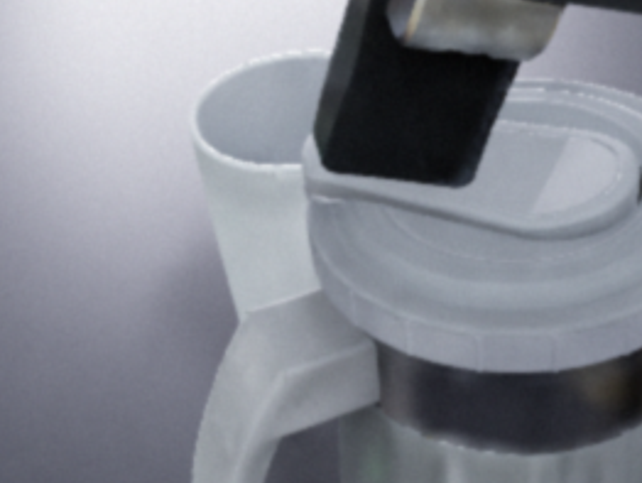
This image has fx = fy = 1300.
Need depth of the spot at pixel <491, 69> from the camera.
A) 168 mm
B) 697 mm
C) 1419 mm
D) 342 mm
A

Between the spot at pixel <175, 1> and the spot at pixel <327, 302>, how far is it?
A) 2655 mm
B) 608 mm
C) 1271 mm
B

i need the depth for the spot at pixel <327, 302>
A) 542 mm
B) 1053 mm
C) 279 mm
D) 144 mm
C

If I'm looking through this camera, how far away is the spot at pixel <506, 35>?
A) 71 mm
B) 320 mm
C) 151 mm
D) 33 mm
C

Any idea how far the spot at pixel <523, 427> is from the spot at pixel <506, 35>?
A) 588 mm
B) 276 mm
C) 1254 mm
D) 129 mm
D

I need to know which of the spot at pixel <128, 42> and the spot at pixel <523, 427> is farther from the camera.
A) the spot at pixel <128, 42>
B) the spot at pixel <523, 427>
A

